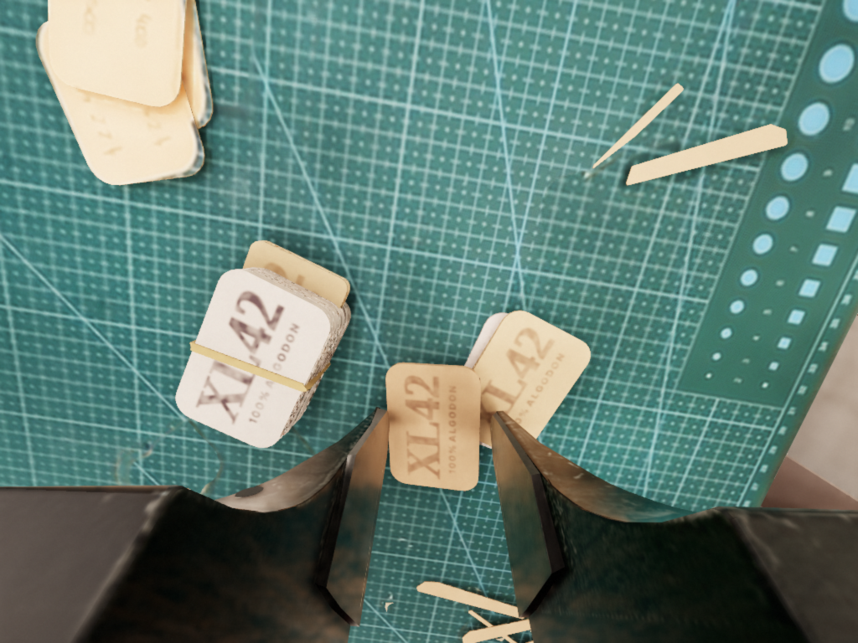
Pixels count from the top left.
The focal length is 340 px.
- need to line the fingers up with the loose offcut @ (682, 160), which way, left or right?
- In the photo, the loose offcut @ (682, 160) is found to the right of the gripper.
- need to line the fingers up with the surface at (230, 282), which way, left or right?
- In the photo, the surface at (230, 282) is found to the left of the gripper.
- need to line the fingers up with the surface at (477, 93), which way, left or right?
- In the photo, the surface at (477, 93) is found to the right of the gripper.
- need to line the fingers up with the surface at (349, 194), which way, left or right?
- In the photo, the surface at (349, 194) is found to the left of the gripper.
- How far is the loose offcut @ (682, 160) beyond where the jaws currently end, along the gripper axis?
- Looking down the gripper's axis, the fingertips are behind the loose offcut @ (682, 160) by 0.051 metres.
